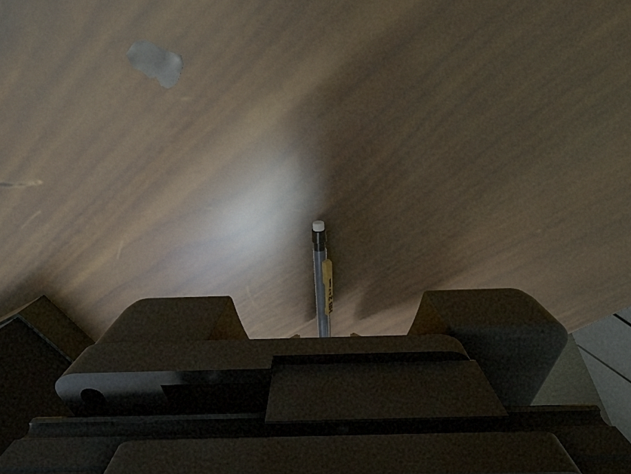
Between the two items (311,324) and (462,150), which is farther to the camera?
(311,324)

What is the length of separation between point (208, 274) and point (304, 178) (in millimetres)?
81

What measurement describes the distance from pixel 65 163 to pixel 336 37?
0.472 ft

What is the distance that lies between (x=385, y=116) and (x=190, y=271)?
0.136 m

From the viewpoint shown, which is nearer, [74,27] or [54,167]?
[74,27]

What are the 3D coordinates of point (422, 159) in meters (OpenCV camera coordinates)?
(0.053, -0.038, 0.131)

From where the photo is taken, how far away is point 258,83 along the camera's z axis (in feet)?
0.388

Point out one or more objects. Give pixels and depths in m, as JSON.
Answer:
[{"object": "writing utensil", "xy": [317, 239], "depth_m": 0.140}]

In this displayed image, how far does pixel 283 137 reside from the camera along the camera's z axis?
0.418ft

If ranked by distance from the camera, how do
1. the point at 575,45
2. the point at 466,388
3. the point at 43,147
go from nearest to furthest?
the point at 466,388 → the point at 575,45 → the point at 43,147

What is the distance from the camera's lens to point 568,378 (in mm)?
1416

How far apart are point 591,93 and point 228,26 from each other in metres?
0.162

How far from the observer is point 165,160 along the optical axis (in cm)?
13.3

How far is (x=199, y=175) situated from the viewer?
135 millimetres

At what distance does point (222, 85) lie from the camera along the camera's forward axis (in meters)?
0.119

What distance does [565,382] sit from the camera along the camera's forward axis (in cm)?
142.6

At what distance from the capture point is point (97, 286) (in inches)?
6.45

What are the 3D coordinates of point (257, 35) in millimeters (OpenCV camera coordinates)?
(-24, -85, 111)
